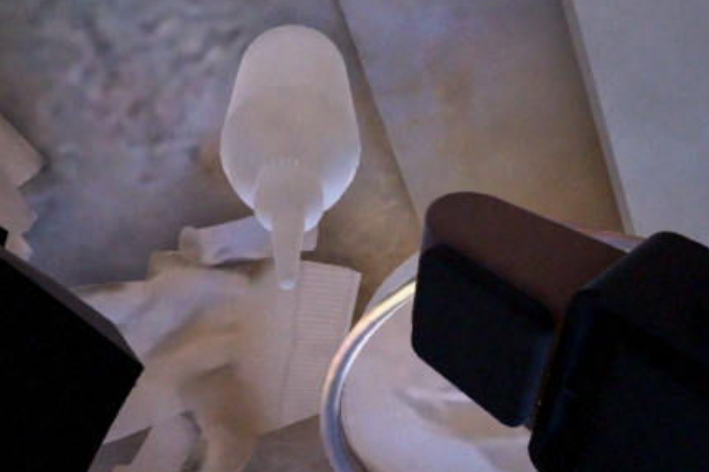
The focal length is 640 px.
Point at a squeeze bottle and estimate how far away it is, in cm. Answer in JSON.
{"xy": [305, 119], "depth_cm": 15.3}
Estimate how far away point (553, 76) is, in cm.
21.9
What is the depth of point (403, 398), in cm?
22.8
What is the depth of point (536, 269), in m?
0.089
